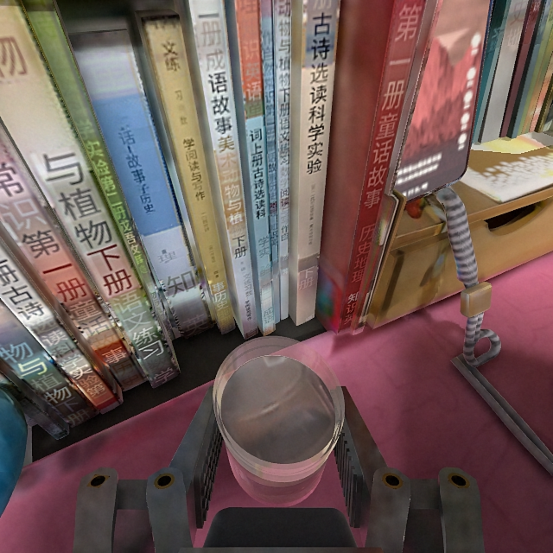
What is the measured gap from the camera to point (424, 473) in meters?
0.201

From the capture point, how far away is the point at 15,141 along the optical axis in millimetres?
123

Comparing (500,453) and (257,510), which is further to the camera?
(500,453)

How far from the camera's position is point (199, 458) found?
4.81 inches

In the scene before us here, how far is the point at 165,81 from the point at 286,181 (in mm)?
81

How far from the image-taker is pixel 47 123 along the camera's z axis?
4.93 inches

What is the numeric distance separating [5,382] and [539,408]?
1.043ft

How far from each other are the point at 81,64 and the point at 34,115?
1.41 inches

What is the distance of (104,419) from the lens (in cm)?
23.6

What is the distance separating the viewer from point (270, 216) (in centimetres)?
21.3

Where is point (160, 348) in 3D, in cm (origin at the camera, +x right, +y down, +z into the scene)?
(-7.7, 4.7, 22.9)

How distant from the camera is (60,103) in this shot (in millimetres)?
124

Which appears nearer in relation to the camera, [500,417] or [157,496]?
[157,496]

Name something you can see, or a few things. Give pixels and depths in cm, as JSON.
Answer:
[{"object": "smartphone", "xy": [448, 106], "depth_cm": 21.3}, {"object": "clear plastic jar", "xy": [263, 396], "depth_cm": 15.4}, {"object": "red storybook", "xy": [364, 93], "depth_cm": 15.4}]

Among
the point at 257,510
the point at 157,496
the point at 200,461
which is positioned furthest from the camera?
the point at 200,461

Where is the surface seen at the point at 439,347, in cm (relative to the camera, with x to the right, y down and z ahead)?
(12.3, 5.4, 26.2)

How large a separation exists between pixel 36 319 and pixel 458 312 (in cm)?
29.3

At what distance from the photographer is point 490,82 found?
0.268 meters
